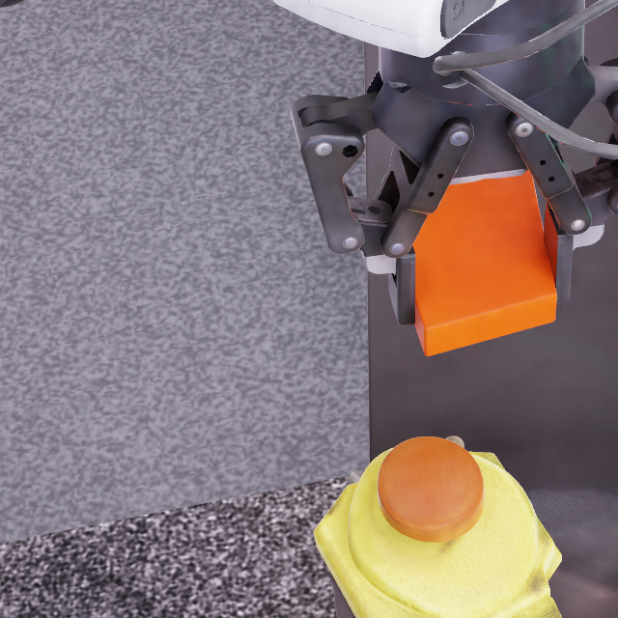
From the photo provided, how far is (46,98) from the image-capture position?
2278mm

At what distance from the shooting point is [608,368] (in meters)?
1.045

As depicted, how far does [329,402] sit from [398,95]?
1.152 m

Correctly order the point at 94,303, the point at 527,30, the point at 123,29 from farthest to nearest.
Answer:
1. the point at 123,29
2. the point at 94,303
3. the point at 527,30

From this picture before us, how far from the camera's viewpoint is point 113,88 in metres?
2.278

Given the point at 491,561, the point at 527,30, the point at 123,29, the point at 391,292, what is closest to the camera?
the point at 527,30

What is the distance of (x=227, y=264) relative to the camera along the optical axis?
214.0 centimetres

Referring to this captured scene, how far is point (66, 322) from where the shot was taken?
6.953 feet

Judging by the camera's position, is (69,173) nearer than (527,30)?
No

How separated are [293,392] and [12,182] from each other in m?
0.354

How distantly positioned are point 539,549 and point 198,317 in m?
1.196

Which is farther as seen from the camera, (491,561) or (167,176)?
(167,176)

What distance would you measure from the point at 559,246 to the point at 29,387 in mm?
1172

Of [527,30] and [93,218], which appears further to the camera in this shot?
[93,218]

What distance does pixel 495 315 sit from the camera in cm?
96.4

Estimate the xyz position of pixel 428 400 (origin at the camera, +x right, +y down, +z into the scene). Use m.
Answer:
(0.050, 0.038, 1.046)

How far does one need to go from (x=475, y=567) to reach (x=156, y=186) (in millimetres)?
1318

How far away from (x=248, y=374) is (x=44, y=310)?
194 mm

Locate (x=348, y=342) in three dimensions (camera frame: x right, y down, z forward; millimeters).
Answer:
(33, 28, 2077)

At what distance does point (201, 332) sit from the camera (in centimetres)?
209.8

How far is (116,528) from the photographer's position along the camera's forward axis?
6.521 ft

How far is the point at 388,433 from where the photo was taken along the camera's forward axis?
1.038 metres

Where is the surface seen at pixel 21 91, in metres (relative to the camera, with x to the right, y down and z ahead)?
(-0.264, -0.200, 2.287)
